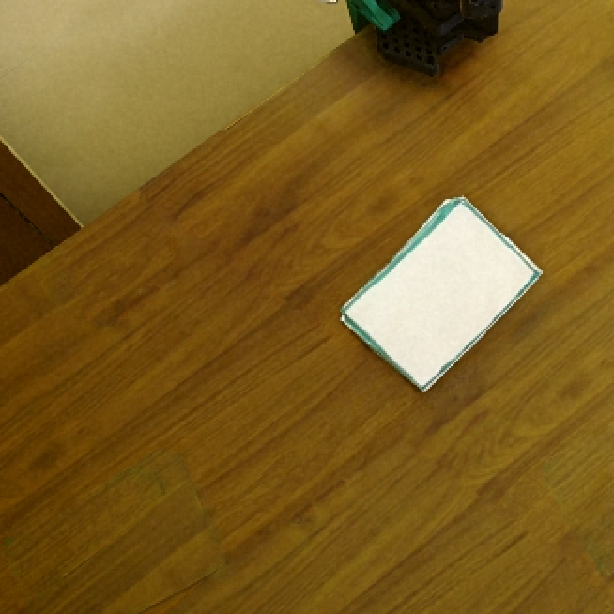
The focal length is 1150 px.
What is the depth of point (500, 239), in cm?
101.5
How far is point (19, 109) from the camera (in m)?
1.675
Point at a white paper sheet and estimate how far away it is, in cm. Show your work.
Location: (419, 327)
Endpoints: (379, 354), (499, 232)
Size in the image = sqrt((499 - 379)**2 + (354 - 232)**2) = 171 px
Physical size ~ 15.1 cm
Depth = focal length * physical size / size in the image = 1150 * 15.1 / 171 = 101.5 cm
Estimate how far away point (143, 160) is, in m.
2.045
